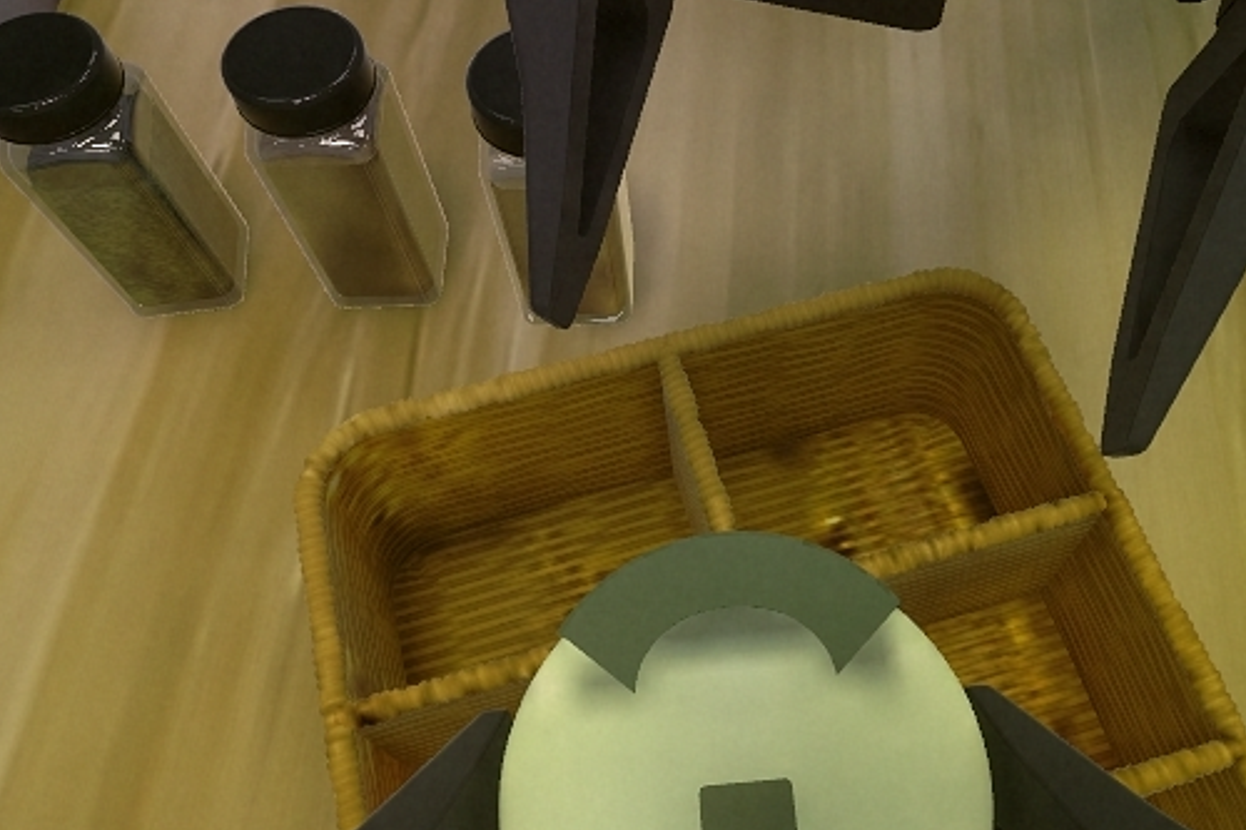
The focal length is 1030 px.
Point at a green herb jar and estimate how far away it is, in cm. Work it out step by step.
Position in the image: (168, 262)
Opposite edges: (75, 249), (206, 162)
Size in pixels = √((206 − 75)² + (249 − 162)²) = 157 px
True size ≈ 5.4 cm
Distance from the camera = focal length × true size ÷ size in pixels = 1030 × 5.4 ÷ 157 = 35.4 cm
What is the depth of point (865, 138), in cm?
43.4
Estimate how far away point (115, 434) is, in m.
0.372
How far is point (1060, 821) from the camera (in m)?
0.081
